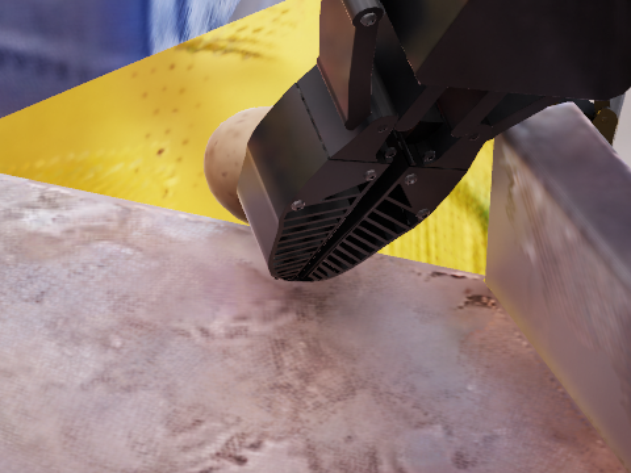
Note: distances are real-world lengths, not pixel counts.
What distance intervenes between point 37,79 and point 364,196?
1224mm

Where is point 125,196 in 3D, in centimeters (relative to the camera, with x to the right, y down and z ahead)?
(-7.0, -1.5, 108.3)

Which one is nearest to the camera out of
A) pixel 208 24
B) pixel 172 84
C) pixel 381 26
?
pixel 381 26

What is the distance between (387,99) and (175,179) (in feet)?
1.012

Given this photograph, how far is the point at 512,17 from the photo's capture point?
2.437 ft

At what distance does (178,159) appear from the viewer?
3.561ft

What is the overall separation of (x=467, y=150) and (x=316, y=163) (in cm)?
4.6

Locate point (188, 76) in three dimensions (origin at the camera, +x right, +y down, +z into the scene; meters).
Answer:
(-0.046, -0.058, 1.060)

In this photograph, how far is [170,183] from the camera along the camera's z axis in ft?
3.579

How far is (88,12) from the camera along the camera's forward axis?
1.976 meters

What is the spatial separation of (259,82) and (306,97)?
0.278 metres

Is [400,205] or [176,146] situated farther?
[176,146]

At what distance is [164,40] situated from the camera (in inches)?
79.92

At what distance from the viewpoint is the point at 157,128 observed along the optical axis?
1.069 meters

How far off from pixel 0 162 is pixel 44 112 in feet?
0.079

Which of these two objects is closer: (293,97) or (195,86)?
(293,97)

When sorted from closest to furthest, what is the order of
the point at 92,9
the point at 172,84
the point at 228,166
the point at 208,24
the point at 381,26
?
the point at 381,26 < the point at 228,166 < the point at 172,84 < the point at 92,9 < the point at 208,24

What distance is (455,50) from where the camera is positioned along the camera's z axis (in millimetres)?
746

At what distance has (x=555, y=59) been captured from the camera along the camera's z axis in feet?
2.517

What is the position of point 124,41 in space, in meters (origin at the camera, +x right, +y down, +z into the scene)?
(-0.130, -0.133, 1.984)

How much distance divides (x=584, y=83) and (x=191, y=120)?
316mm

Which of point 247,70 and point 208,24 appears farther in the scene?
point 208,24

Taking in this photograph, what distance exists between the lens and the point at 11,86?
2.040m
